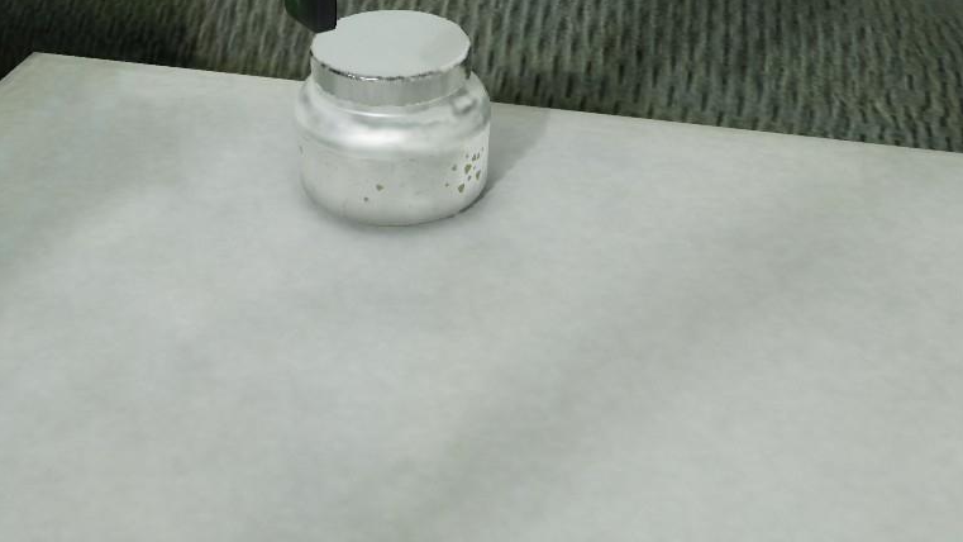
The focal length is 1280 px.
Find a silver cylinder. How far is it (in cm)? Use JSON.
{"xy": [358, 74], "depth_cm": 48.1}
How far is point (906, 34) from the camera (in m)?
0.798
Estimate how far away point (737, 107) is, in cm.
69.8
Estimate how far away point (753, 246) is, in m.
0.490
